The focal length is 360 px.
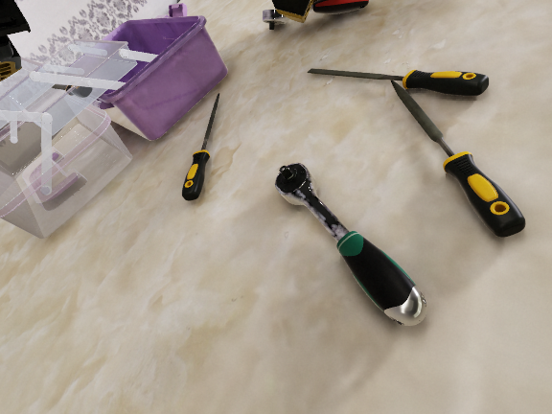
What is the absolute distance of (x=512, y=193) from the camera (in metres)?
0.21

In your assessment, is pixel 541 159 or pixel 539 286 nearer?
pixel 539 286

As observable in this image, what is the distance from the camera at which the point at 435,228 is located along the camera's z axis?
214 millimetres

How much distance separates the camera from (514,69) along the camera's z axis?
26.6 cm

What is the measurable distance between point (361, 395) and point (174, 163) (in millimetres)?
292

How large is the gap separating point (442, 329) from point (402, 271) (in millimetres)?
32

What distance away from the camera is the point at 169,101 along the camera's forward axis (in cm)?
42.4

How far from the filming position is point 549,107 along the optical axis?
23.3 centimetres

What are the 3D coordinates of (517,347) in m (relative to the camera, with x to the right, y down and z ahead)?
(0.106, 0.061, 0.163)

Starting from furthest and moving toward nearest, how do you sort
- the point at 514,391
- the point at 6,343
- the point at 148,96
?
the point at 148,96 > the point at 6,343 > the point at 514,391

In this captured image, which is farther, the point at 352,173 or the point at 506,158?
the point at 352,173

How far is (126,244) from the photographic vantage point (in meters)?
0.33

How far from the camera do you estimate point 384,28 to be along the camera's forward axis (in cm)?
37.6

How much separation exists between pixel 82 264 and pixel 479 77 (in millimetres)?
366

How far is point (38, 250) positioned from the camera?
1.290ft

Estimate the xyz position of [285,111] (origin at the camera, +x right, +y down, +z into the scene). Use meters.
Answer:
(0.008, -0.094, 0.358)

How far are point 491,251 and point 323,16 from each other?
0.37 meters
